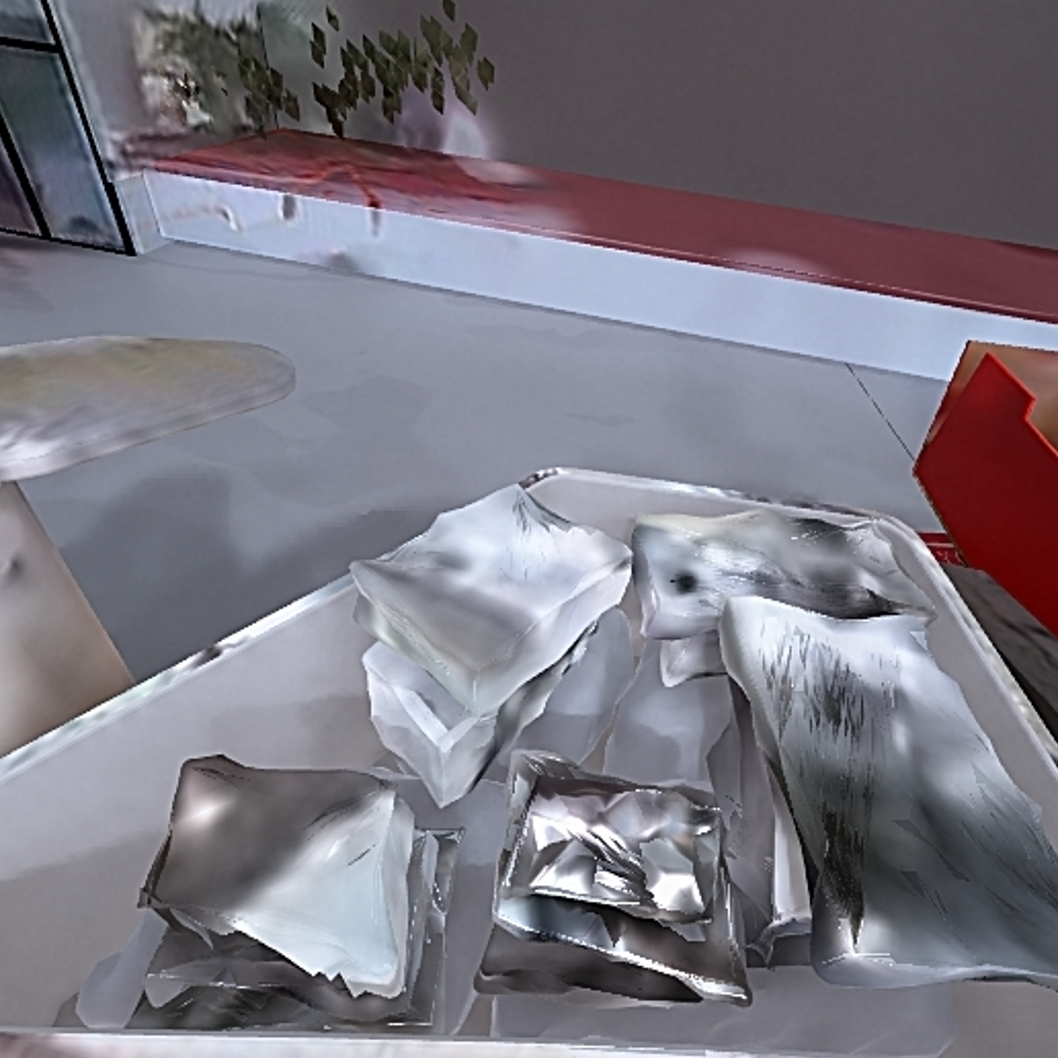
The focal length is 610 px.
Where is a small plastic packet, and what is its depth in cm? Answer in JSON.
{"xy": [532, 562], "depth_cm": 14.8}
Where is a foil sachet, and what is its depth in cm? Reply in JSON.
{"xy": [581, 839], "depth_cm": 11.4}
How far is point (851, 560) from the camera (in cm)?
17.6
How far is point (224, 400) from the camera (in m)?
0.24
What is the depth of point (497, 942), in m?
0.11
